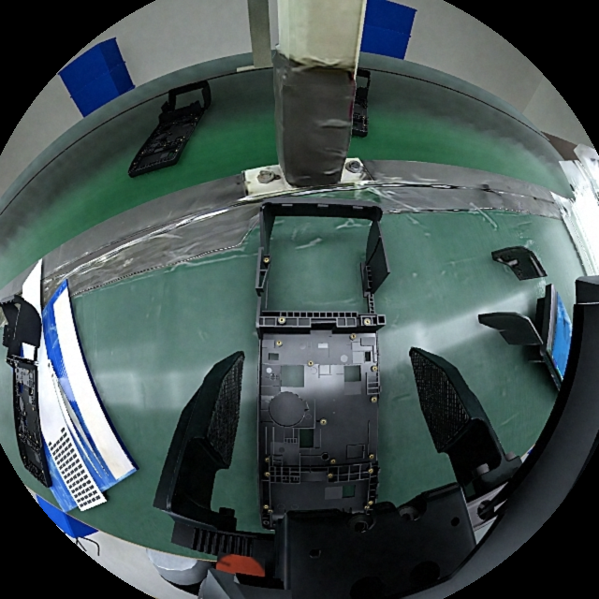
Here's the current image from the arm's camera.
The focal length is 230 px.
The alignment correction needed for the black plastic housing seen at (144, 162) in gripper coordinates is 22.0 centimetres to the left and 12.7 centimetres up.
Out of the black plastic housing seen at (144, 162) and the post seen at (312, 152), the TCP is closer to the post.
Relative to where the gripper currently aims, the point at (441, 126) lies 23.2 centimetres to the right and 20.7 centimetres up.
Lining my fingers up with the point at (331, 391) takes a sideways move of 0.6 centimetres to the right.
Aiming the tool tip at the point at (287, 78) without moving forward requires 2.1 centimetres to the left and 14.6 centimetres up.
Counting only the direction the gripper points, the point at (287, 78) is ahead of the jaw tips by 6.5 centimetres.
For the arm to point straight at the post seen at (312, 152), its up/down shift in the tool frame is 10.0 centimetres up.
